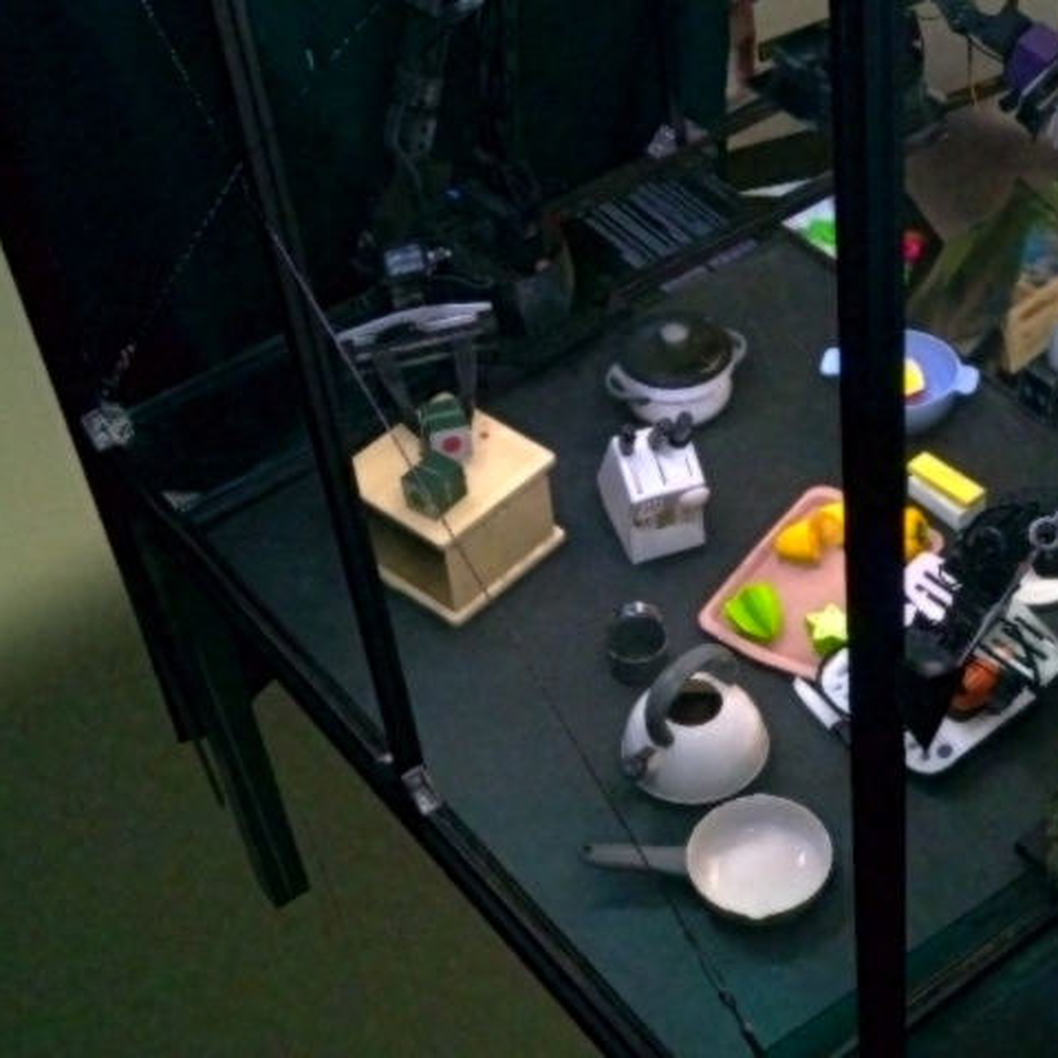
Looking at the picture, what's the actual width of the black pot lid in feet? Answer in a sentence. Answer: From the image, the width of the black pot lid is estimated at 0.4 ft.
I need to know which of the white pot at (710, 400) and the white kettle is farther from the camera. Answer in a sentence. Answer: Of the white pot at (710, 400) and the white kettle, the one sitting further away is the white pot.
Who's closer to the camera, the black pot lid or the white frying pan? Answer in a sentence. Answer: Depth-wise, of the black pot lid and the white frying pan, the nearer is the white frying pan.
